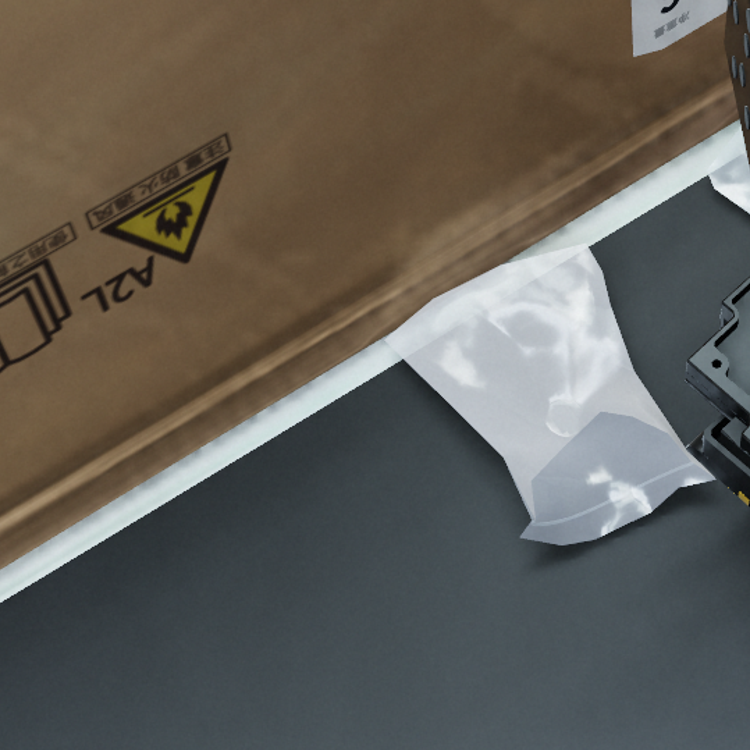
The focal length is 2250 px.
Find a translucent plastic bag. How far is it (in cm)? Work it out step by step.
Pixel: (619, 457)
Edge pixels: (477, 277), (615, 528)
Span in the image = √((615 − 477)² + (528 − 277)²) = 286 px
Actual span ≈ 8.7 cm
Distance = focal length × actual span / span in the image = 2250 × 8.7 / 286 = 68.4 cm
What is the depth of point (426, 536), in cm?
63.4
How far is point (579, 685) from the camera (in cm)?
60.9
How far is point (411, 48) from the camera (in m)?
0.571
